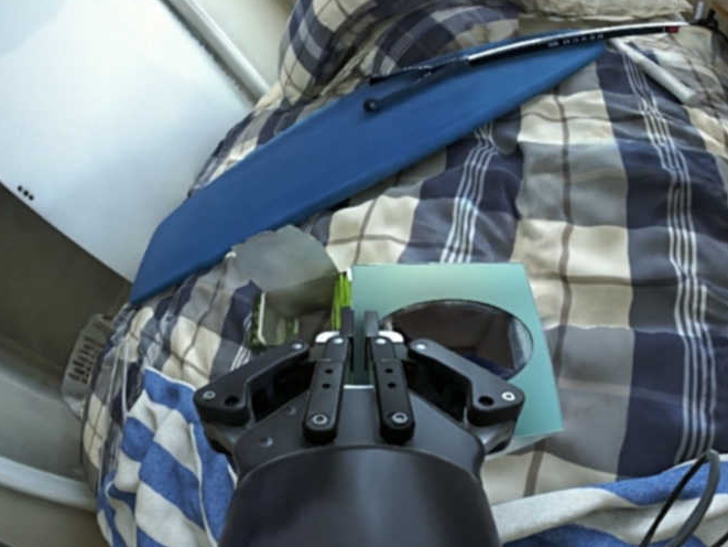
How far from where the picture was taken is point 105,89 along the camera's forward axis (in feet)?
2.779

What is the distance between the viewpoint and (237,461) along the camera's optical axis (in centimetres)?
9.4

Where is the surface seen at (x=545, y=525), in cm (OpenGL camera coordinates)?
(13.1, -17.7, -18.1)

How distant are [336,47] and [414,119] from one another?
409 mm

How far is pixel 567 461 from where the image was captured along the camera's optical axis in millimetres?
243

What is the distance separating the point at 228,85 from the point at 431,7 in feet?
3.083

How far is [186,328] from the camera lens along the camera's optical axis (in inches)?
23.92

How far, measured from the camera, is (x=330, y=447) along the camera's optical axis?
7.1 centimetres

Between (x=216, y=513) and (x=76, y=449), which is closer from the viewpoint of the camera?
(x=216, y=513)

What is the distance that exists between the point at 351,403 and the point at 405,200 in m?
0.428

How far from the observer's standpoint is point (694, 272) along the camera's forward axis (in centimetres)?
27.1

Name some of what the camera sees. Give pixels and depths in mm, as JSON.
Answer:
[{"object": "long blue board", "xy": [192, 234], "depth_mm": 803}, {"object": "laundry basket", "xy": [91, 330], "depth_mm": 1242}]

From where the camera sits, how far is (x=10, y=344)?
1042 mm

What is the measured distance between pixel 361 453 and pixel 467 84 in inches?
26.55

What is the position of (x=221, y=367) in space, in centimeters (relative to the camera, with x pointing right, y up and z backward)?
(-23.2, -15.3, -52.7)

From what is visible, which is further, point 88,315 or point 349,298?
point 88,315

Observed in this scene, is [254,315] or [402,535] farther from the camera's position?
[254,315]

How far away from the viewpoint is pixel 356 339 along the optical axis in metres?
0.185
